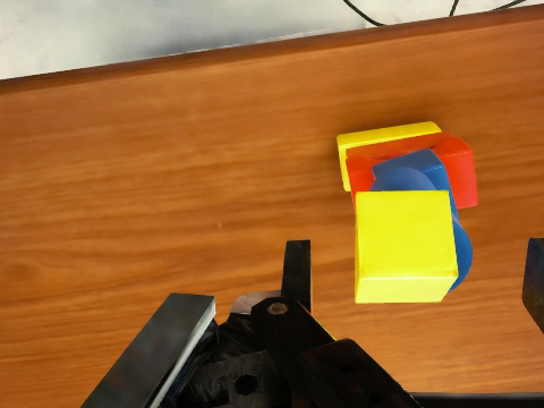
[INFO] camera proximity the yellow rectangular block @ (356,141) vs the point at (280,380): point at (280,380)
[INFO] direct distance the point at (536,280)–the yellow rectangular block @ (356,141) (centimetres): 18.8
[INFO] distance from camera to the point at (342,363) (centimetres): 9.7
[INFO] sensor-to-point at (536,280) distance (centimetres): 15.3
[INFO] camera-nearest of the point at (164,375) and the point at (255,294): point at (164,375)
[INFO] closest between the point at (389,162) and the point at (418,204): point at (418,204)
